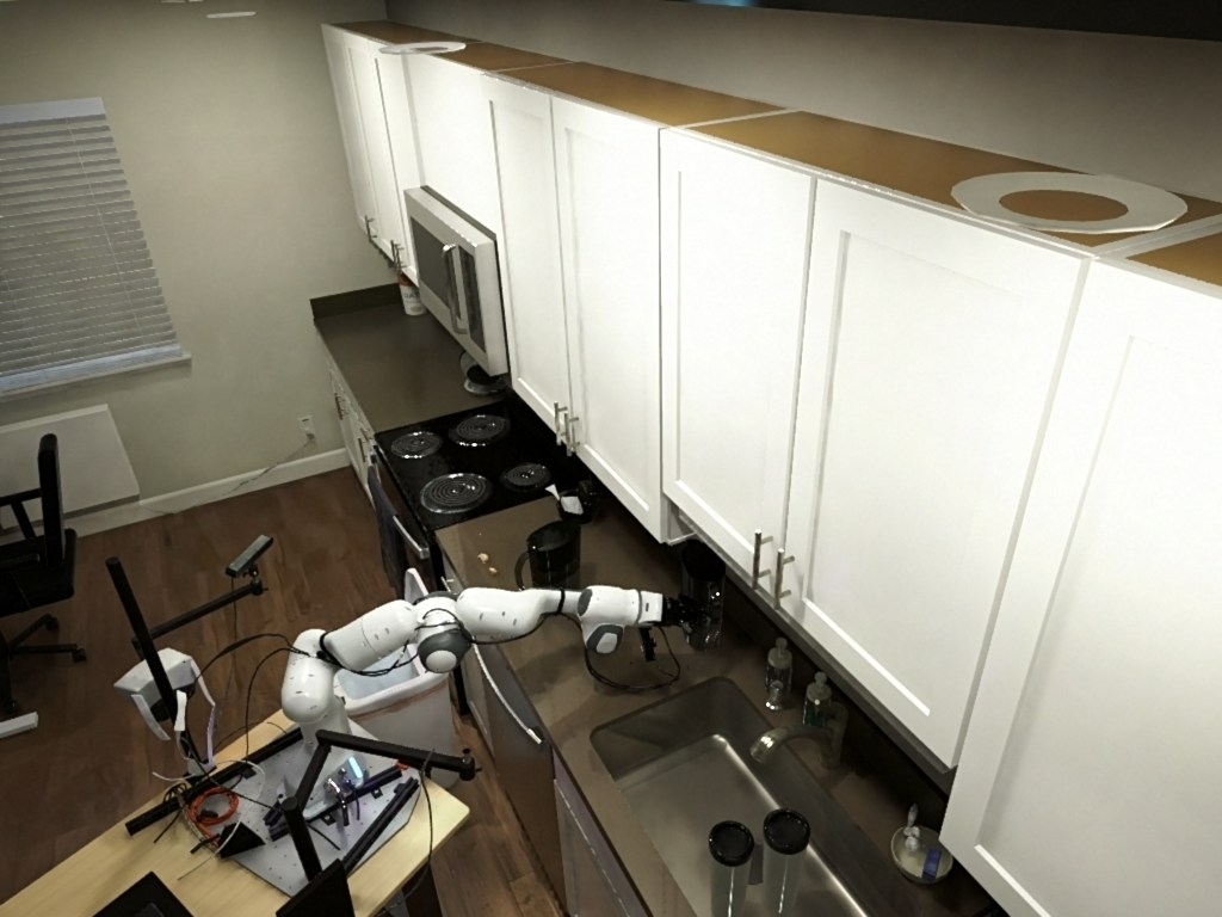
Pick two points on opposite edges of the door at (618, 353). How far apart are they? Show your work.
Physical size ≈ 90.2 cm
Edges: (609, 109), (624, 504)
Apparent size = √((624 - 609)² + (504 - 109)²) = 395 px
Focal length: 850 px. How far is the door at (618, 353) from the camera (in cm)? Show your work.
Depth = focal length × physical size / apparent size = 850 × 90.2 / 395 = 194.1 cm
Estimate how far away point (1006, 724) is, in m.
1.113
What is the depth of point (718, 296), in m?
1.483
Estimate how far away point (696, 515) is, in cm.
176.7
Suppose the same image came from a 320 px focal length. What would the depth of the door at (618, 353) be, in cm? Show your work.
Depth = focal length × physical size / apparent size = 320 × 90.2 / 395 = 73.1 cm
